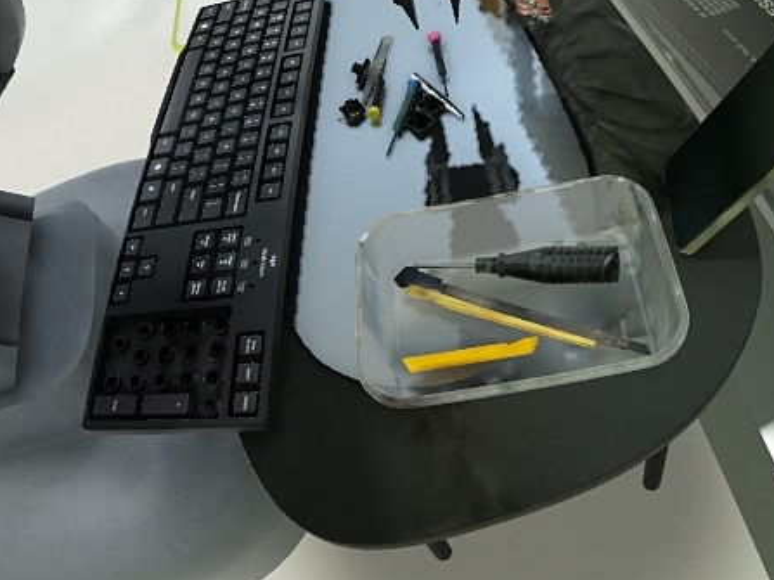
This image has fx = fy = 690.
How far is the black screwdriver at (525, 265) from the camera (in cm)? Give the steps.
Real size ≈ 12.3 cm
Opposite edges: (410, 265), (619, 265)
Apparent size = 619 - 410 = 209 px
Depth = focal length * real size / apparent size = 690 * 12.3 / 209 = 40.6 cm
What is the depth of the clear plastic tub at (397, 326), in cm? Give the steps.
Real size ≈ 17.3 cm
Opposite edges: (355, 321), (673, 263)
Apparent size = sqrt((673 - 355)^2 + (321 - 263)^2) = 323 px
Depth = focal length * real size / apparent size = 690 * 17.3 / 323 = 37.0 cm
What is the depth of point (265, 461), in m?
0.356
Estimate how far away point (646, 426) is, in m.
0.340
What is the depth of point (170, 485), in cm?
53.6
